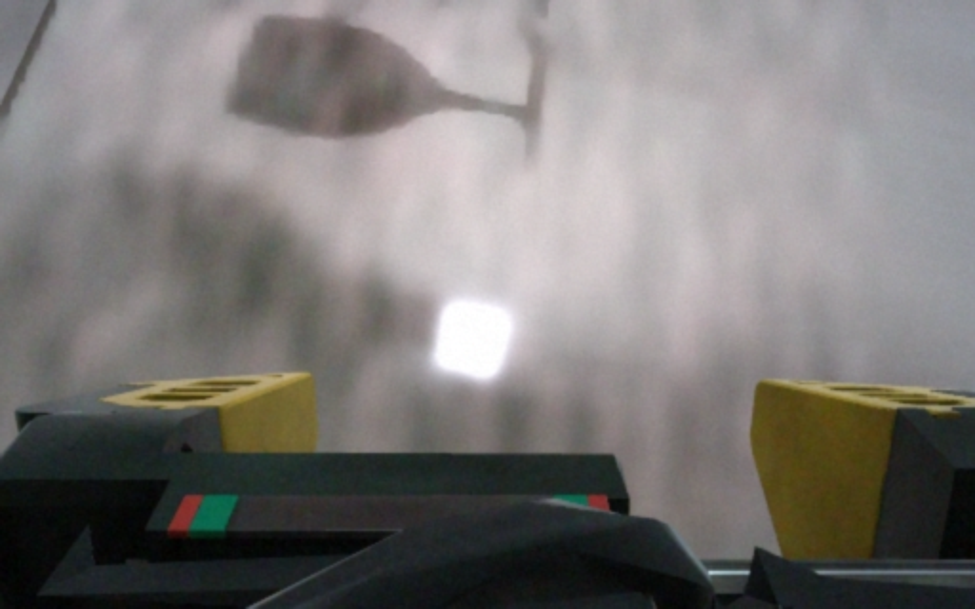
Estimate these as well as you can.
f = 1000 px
Prompt: How far vertically does the spot at (741, 497) sit from the gripper's forward line, in the gripper's own frame, in mm? Use a full sentence.
Response: The TCP, moving up or down in the tool frame to center on the spot at (741, 497), needs to go 204 mm down.

Prompt: Along the approach direction, how far is the spot at (442, 177) past the fingertips, in mm? Use a full sentence.
Response: Looking down the gripper's axis, the fingertips are behind the spot at (442, 177) by 422 mm.

Prompt: my fingertips and the spot at (159, 303), less than 300 mm apart? (Y/N)
Response: N

Prompt: gripper to the spot at (741, 497): go left or go right? Use a full sentence.
Response: In the photo, the spot at (741, 497) is found to the right of the gripper.

Prompt: Sideways, where's the spot at (442, 177) compared to the fingertips, in mm? Use a full sentence.
Response: The TCP must translate sideways to align with the spot at (442, 177), by 37 mm to the left.

